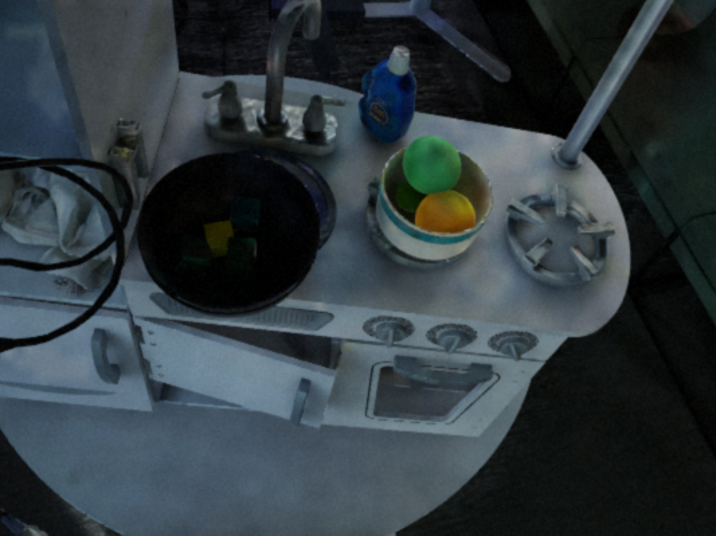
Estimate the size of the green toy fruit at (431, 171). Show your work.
True size ~ 6.0 cm
Opposite edges: (431, 135), (431, 193)
Size in pixels = 193 - 135 = 58 px
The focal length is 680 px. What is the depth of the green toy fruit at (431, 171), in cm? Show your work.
Distance = focal length * true size / size in pixels = 680 * 6.0 / 58 = 70.3 cm
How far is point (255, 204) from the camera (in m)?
0.704
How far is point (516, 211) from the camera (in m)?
0.816
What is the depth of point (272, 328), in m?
0.784
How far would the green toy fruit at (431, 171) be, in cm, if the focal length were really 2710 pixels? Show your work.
Distance = focal length * true size / size in pixels = 2710 * 6.0 / 58 = 280.3 cm
